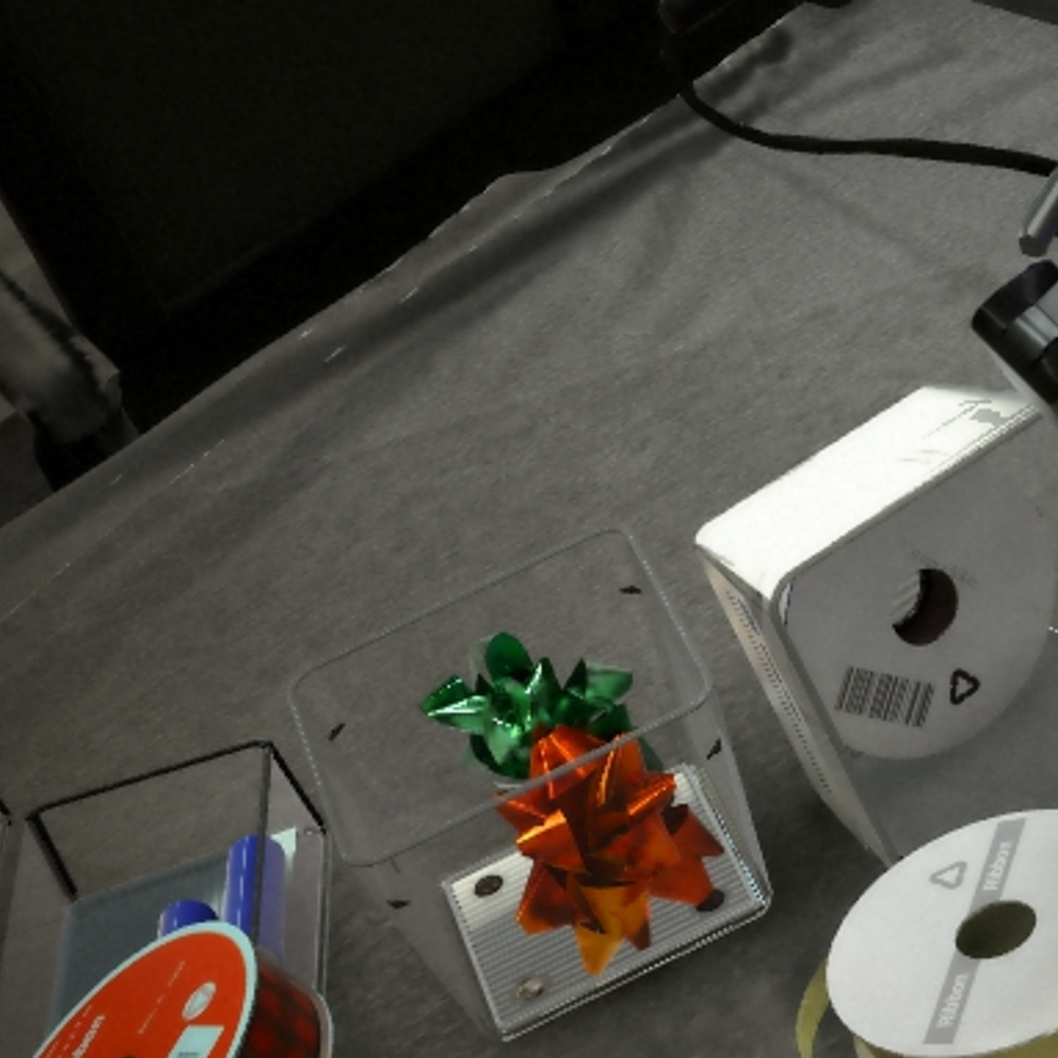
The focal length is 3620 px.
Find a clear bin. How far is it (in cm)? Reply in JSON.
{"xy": [470, 893], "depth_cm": 88.9}
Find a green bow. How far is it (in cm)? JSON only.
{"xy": [515, 727], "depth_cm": 93.1}
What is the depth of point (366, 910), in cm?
99.5
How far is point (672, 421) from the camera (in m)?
1.158
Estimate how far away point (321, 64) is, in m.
2.006
